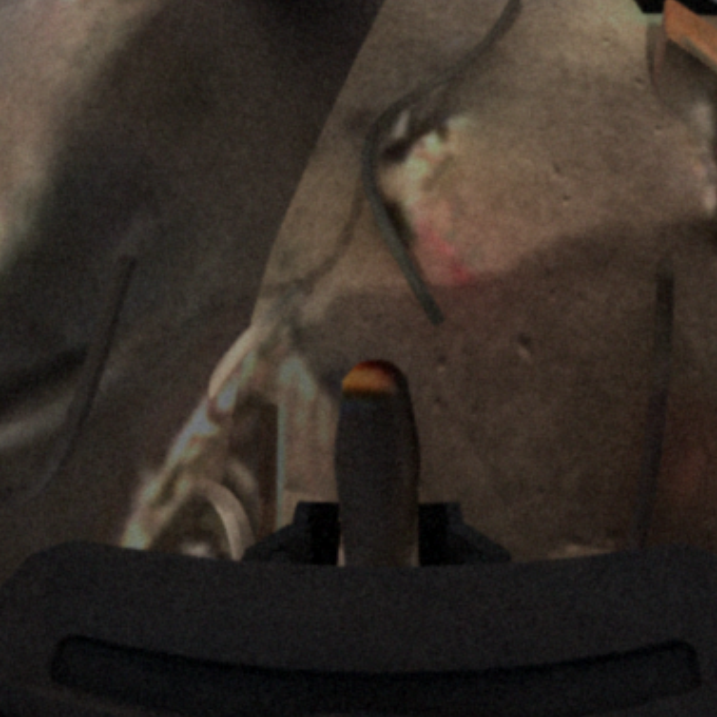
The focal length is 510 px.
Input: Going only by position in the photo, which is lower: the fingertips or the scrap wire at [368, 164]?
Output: the fingertips
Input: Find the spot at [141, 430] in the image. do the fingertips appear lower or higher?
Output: lower
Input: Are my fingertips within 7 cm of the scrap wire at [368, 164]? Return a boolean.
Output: false
